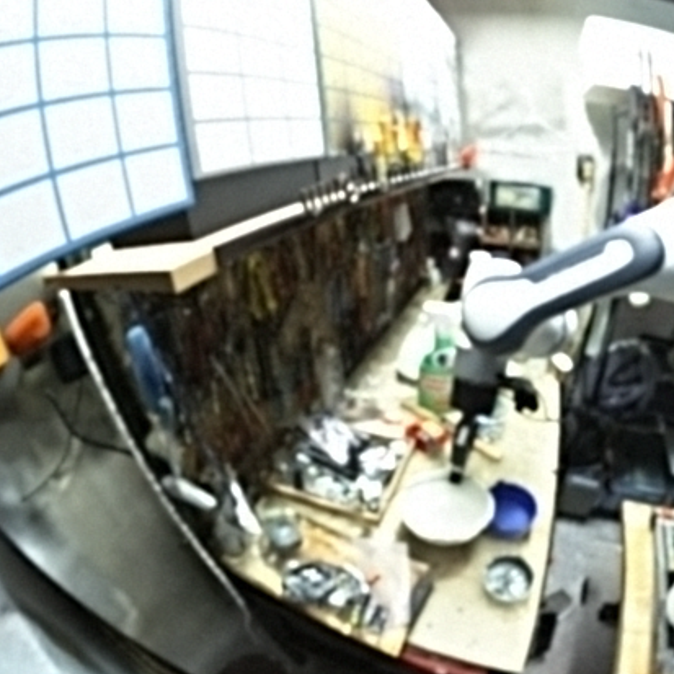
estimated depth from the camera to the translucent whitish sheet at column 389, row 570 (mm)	500
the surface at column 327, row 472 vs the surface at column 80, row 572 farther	surface at column 327, row 472
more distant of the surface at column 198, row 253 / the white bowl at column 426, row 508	white bowl at column 426, row 508
